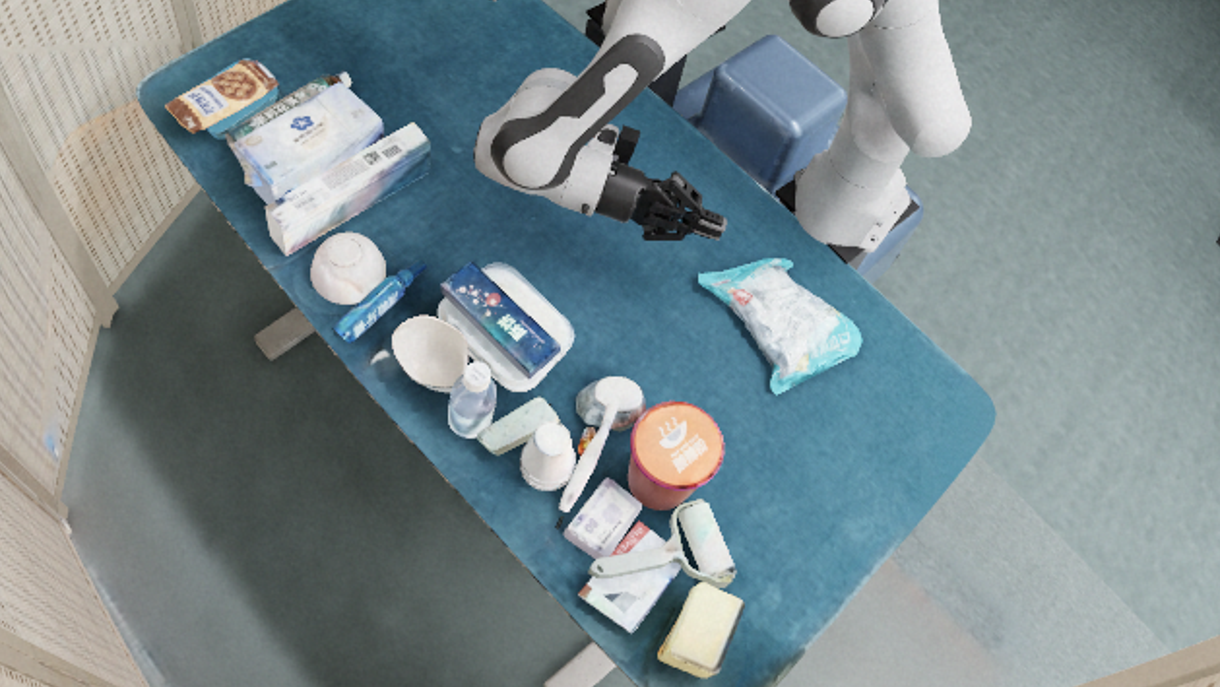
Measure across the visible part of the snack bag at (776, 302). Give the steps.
True span ≈ 20.1 cm
Edges: (750, 264), (822, 370)
Span in the image = sqrt((822 - 750)^2 + (370 - 264)^2) = 128 px
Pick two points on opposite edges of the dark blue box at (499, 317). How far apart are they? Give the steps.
True span ≈ 17.9 cm
Edges: (455, 273), (546, 364)
Span in the image = sqrt((546 - 455)^2 + (364 - 273)^2) = 129 px
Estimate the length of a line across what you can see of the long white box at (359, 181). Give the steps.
True span ≈ 28.0 cm
Edges: (270, 234), (429, 141)
Span in the image = sqrt((429 - 270)^2 + (234 - 141)^2) = 184 px
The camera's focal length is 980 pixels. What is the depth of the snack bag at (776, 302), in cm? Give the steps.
Depth = focal length * true span / span in the image = 980 * 20.1 / 128 = 153.9 cm
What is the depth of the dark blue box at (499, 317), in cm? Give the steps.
Depth = focal length * true span / span in the image = 980 * 17.9 / 129 = 136.0 cm
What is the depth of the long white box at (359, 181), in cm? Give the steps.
Depth = focal length * true span / span in the image = 980 * 28.0 / 184 = 149.1 cm
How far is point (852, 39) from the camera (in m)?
1.329
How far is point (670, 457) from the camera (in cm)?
120.0
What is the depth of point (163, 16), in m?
1.843
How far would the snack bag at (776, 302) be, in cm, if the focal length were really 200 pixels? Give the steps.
Depth = focal length * true span / span in the image = 200 * 20.1 / 128 = 31.4 cm
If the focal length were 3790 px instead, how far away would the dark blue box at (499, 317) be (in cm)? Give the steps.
Depth = focal length * true span / span in the image = 3790 * 17.9 / 129 = 525.9 cm
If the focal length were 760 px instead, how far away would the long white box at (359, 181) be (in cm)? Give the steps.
Depth = focal length * true span / span in the image = 760 * 28.0 / 184 = 115.7 cm
